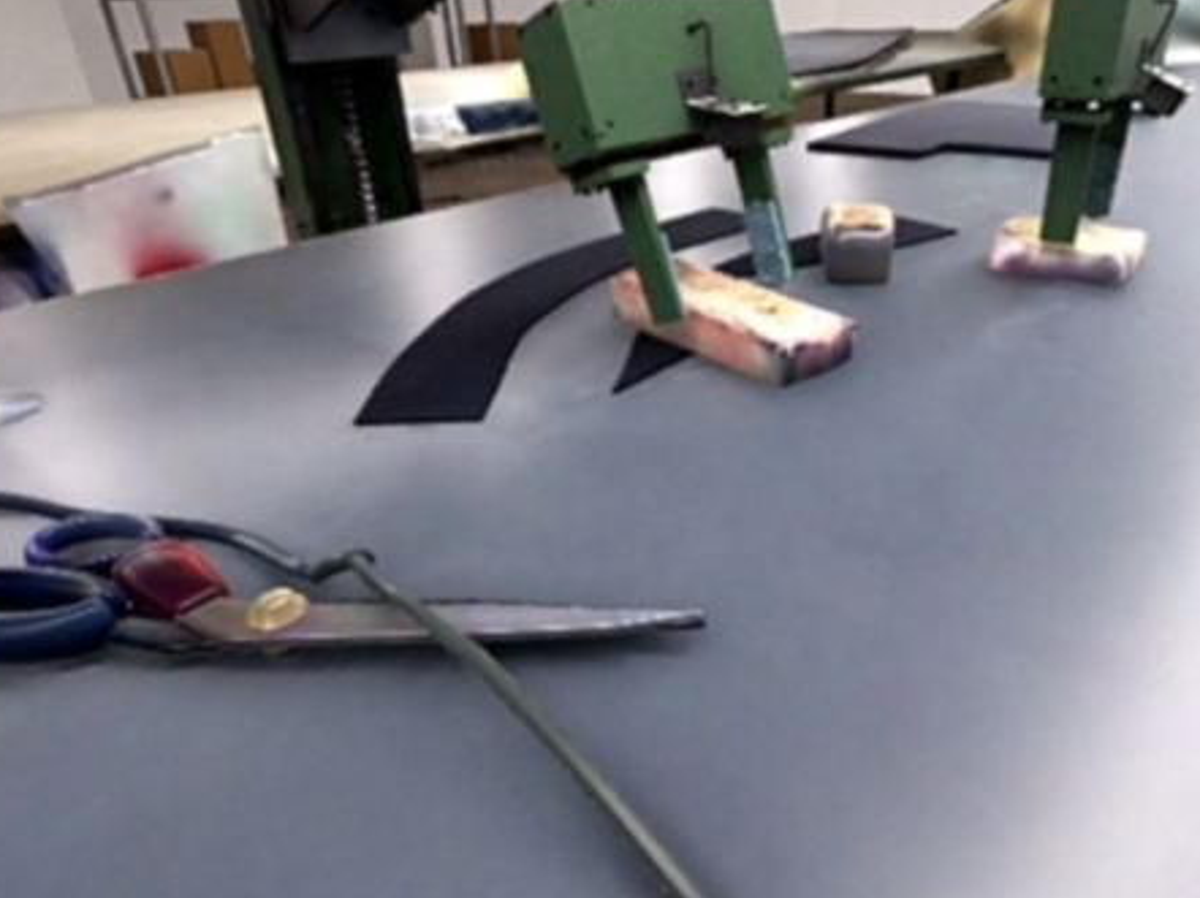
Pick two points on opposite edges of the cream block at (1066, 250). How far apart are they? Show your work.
True size ≈ 10.4 cm
Endpoints: (991, 240), (1142, 262)
Size in the image = √((1142 − 991)² + (262 − 240)²) = 153 px
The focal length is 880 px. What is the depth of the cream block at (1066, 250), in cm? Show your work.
Depth = focal length × true size ÷ size in the image = 880 × 10.4 ÷ 153 = 59.8 cm
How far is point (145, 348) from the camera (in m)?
0.55
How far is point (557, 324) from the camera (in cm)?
57.0
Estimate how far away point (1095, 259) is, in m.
0.60
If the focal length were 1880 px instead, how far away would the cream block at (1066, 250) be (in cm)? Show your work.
Depth = focal length × true size ÷ size in the image = 1880 × 10.4 ÷ 153 = 127.8 cm
